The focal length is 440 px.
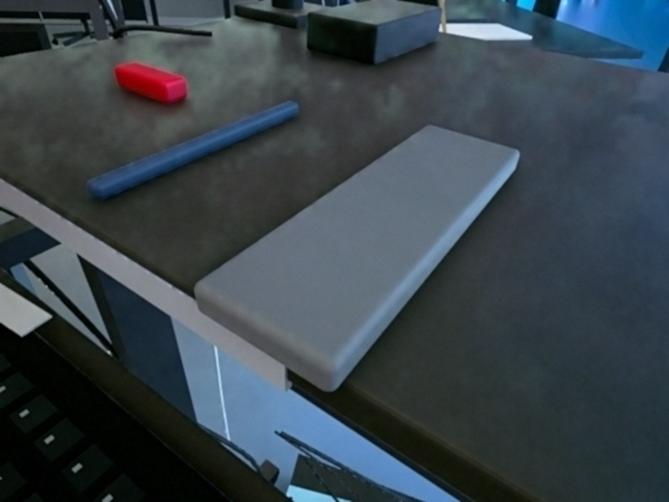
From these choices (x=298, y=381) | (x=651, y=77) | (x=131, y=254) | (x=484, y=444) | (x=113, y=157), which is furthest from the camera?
(x=651, y=77)

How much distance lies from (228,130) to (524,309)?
0.161 m

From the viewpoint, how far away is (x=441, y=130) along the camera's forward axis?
223mm

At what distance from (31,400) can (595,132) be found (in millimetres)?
329

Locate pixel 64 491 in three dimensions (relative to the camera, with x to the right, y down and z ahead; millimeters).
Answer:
(-101, 90, 163)

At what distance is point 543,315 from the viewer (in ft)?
0.452

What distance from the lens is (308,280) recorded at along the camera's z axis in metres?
0.127

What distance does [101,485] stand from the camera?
164 millimetres

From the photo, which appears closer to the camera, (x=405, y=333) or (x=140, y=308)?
(x=405, y=333)

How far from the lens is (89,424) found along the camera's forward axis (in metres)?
0.184

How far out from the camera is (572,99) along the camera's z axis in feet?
1.029

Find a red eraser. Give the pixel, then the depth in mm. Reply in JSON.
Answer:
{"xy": [165, 90], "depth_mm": 259}

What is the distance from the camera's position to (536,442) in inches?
4.09

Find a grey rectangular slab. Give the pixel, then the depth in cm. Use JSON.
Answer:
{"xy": [404, 201], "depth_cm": 16.5}

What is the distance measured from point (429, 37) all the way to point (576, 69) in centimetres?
13.5

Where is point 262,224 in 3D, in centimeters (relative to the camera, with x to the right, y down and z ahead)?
(-2.8, -1.0, 16.9)

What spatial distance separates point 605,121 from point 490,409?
251mm

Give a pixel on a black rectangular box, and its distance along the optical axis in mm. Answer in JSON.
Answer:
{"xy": [405, 24], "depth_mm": 373}

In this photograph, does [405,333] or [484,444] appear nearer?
[484,444]

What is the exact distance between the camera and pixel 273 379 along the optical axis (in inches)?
5.28

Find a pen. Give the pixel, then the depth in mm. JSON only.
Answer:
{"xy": [217, 141], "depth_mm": 214}
